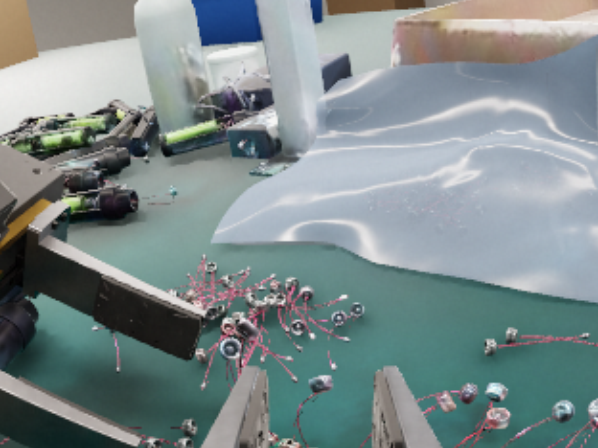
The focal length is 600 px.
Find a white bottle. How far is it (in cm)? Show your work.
Position in the image: (173, 39)
Edge pixels: (140, 51), (198, 39)
Size in the image = √((198 − 140)² + (51 − 39)²) = 59 px
Actual size ≈ 6.2 cm
Distance = focal length × actual size / size in the image = 600 × 6.2 / 59 = 63.1 cm
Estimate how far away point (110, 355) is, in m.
0.28
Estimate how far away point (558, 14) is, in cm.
69.9
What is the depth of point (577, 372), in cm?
22.1
